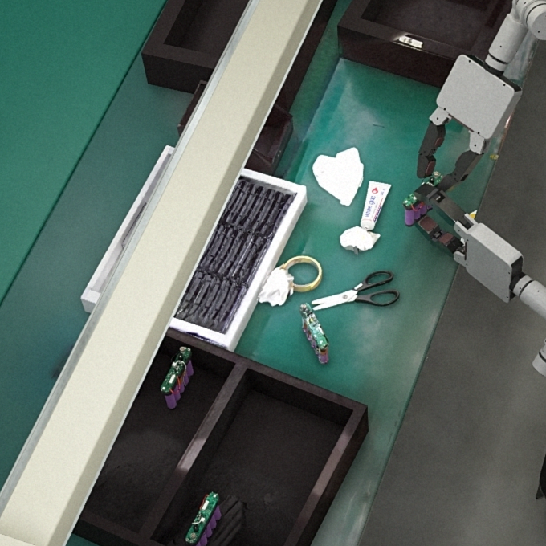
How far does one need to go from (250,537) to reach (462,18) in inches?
57.76

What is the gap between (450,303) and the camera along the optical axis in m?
4.051

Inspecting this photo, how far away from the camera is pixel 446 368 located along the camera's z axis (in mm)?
3936

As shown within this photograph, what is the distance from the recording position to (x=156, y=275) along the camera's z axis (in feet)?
6.008

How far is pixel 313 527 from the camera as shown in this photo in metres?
2.843

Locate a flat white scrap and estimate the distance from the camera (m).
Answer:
(339, 172), 3.375 m

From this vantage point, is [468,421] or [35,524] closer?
[35,524]

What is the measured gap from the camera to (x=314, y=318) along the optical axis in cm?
305.7

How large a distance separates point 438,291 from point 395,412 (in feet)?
1.042

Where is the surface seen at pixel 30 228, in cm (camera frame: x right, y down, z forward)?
(-56.9, -10.4, 336.1)

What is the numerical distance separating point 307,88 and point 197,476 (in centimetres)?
108.9

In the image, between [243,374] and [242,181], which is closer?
[243,374]

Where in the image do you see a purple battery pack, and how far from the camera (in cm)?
(414, 205), 313.7 cm

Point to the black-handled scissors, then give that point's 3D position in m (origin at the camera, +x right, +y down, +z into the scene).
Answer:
[333, 301], at (0.134, 0.063, 3.179)

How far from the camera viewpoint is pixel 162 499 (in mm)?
2828

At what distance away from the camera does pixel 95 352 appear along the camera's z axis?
1.775 m

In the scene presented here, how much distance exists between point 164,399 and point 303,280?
0.426 meters

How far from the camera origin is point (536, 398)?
3.865 meters

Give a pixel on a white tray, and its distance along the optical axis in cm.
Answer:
[227, 340], 308.5 cm

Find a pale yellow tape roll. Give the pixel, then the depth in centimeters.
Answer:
(301,258), 323.7 centimeters

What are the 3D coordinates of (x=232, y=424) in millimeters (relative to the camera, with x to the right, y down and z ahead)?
(-85, 318, 3014)

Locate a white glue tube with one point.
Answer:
(373, 205)

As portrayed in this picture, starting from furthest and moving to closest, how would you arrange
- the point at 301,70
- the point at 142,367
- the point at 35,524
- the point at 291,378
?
the point at 301,70
the point at 291,378
the point at 142,367
the point at 35,524
